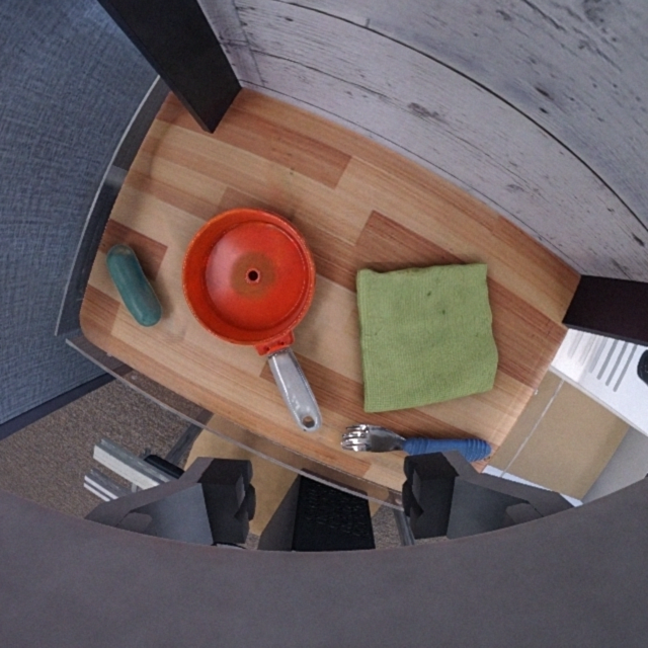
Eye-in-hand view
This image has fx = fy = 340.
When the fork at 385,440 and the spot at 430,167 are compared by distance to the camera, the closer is the spot at 430,167.
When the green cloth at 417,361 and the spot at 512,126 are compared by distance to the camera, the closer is the spot at 512,126.
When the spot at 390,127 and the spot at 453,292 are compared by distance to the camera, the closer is the spot at 390,127.
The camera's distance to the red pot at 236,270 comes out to 0.234 m.
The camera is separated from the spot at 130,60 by 0.178 m.
